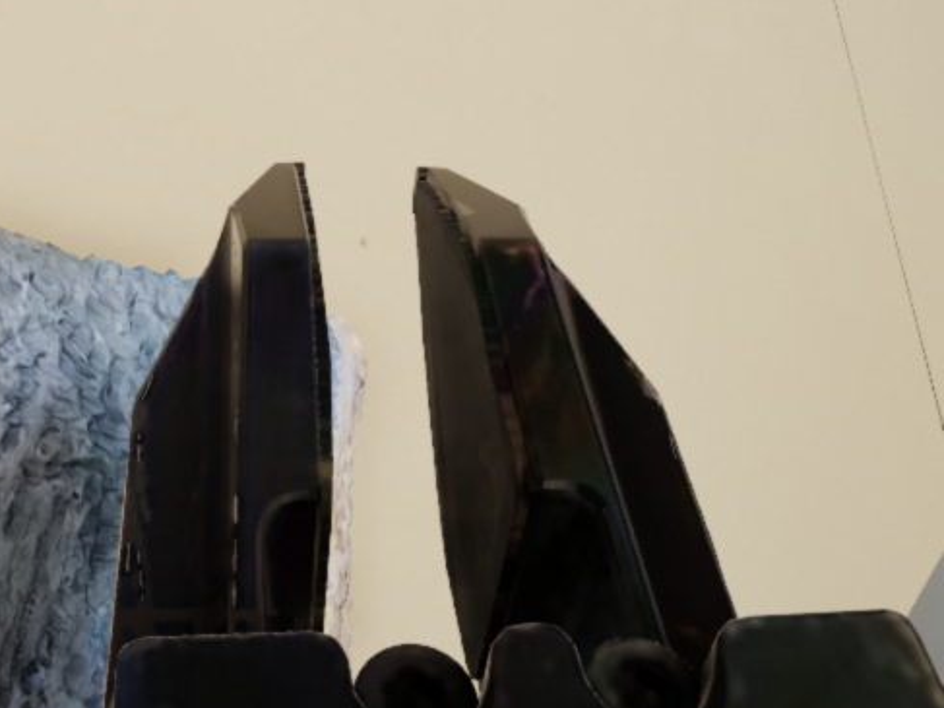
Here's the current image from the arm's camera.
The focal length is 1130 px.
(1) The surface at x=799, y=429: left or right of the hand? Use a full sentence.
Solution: Aligning the TCP with the surface at x=799, y=429 requires a shift to the right.
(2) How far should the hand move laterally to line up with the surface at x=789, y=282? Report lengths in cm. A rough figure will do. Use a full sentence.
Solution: The side-to-side move that centers the gripper on the surface at x=789, y=282 is 21 cm to the right.
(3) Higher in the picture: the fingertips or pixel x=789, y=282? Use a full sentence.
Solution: The fingertips are higher in the picture.
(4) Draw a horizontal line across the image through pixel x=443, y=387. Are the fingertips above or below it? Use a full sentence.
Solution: The fingertips appear above pixel x=443, y=387 in the image.
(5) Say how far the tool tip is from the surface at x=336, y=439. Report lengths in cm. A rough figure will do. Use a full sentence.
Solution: The Euclidean distance from the gripper fingertips to the surface at x=336, y=439 is 13 cm.
